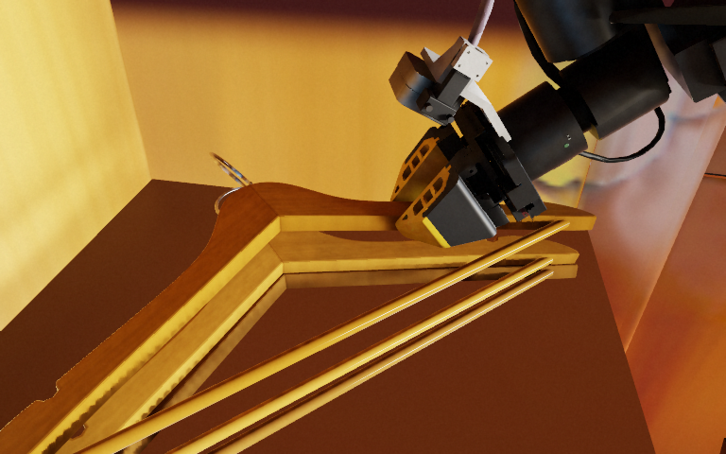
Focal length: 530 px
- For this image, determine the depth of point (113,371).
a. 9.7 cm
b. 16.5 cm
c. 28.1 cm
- c. 28.1 cm
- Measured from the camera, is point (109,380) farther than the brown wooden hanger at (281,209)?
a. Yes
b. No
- b. No
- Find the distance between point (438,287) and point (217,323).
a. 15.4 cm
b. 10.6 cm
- a. 15.4 cm
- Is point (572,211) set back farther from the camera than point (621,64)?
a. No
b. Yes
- b. Yes
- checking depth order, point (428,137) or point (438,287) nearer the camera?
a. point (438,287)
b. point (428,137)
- a. point (438,287)
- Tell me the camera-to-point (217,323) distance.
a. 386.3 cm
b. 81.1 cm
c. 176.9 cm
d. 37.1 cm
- d. 37.1 cm
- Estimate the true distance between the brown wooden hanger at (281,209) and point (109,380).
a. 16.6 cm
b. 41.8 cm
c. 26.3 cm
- a. 16.6 cm
